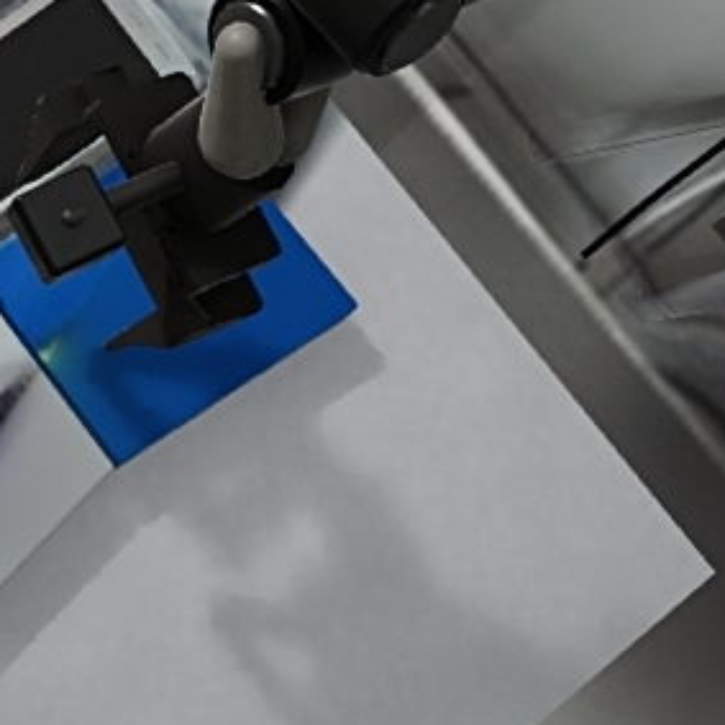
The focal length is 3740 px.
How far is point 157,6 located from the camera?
1979mm

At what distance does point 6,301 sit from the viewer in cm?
191.8

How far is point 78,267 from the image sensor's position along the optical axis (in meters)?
1.700

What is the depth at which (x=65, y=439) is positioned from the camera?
1911 millimetres

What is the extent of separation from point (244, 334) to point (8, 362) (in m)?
0.125

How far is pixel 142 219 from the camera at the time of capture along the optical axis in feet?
5.758

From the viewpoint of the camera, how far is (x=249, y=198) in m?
1.738

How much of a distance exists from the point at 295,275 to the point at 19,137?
162 millimetres

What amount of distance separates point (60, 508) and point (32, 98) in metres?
0.215

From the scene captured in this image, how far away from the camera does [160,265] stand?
176.0 centimetres

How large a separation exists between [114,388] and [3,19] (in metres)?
0.202

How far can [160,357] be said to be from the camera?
193.1 cm

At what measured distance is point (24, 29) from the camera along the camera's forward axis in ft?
6.374

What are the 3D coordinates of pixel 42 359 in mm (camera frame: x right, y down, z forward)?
(-164, -1, 1917)

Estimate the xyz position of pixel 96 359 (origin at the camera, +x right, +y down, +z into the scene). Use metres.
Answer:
(-0.137, -0.001, 1.923)

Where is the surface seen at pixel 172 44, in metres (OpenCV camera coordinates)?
(-0.099, -0.167, 1.960)
